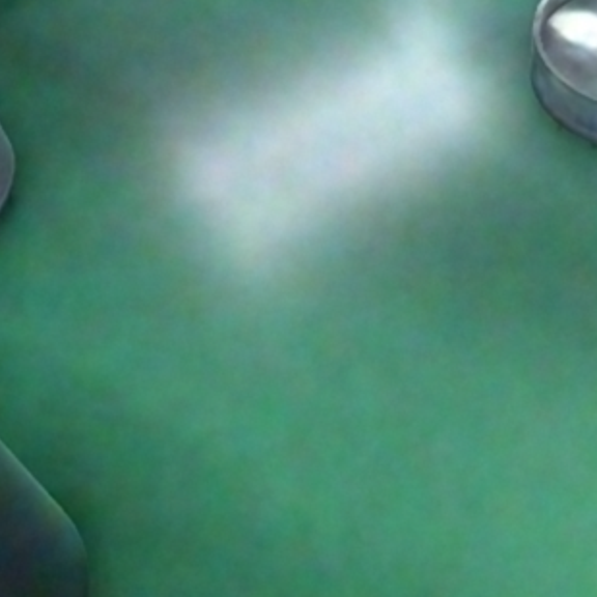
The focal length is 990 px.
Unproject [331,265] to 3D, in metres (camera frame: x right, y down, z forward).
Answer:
(0.009, -0.008, 0.251)

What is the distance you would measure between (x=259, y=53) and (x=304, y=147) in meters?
0.04

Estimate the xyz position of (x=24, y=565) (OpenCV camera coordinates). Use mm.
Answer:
(-47, 47, 180)

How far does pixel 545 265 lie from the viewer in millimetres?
243

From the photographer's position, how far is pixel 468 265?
0.806 feet

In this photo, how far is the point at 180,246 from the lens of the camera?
10.27 inches

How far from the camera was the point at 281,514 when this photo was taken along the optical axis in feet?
0.70

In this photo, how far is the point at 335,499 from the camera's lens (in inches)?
8.46

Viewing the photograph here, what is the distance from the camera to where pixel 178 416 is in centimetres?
23.2

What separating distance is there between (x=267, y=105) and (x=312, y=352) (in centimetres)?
8.3

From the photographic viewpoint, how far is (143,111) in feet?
0.95

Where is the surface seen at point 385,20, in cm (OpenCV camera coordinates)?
(2.7, -8.1, 30.0)

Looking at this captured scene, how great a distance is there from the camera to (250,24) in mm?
306

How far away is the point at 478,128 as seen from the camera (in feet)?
0.89
